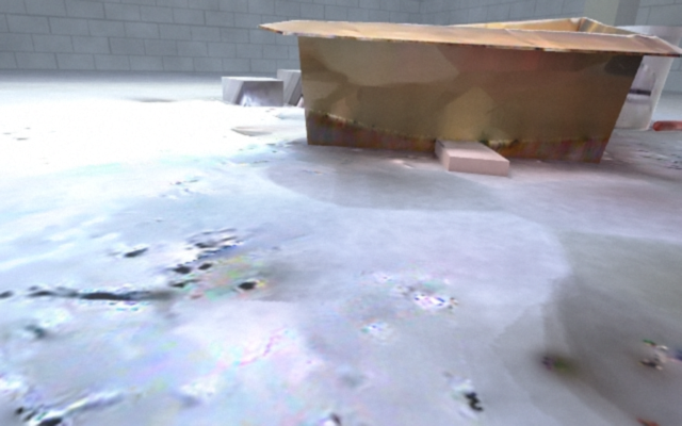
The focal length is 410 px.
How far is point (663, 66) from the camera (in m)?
1.358
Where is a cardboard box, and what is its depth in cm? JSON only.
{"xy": [584, 81], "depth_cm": 85.7}
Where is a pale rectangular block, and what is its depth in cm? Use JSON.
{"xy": [450, 154], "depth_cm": 80.9}
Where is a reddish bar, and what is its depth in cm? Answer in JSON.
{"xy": [664, 124], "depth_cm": 139.8}
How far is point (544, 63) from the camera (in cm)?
86.3
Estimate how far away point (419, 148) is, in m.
0.986
